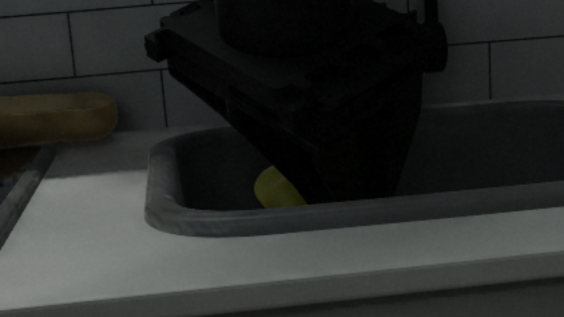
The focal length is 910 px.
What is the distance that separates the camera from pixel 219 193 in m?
0.484

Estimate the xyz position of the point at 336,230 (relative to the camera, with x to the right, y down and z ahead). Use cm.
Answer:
(1.9, 2.5, 31.8)

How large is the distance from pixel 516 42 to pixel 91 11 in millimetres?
255

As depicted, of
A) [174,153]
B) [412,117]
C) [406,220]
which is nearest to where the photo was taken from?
[406,220]

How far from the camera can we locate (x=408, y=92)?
1.231 feet

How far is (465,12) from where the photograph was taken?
0.547 meters

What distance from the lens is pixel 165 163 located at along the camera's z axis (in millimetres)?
410

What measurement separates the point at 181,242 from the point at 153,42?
10.5cm

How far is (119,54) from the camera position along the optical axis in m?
0.528

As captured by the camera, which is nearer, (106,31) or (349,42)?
(349,42)

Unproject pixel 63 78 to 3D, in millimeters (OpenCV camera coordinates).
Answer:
(-126, -46, 527)

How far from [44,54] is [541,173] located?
11.36 inches

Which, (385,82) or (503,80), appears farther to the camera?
(503,80)

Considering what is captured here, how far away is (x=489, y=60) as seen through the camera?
55.5cm

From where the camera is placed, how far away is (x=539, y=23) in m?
0.554

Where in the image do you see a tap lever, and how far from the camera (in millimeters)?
[437,43], 507 millimeters

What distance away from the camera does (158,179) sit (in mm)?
380

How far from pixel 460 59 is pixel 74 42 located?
0.230 metres
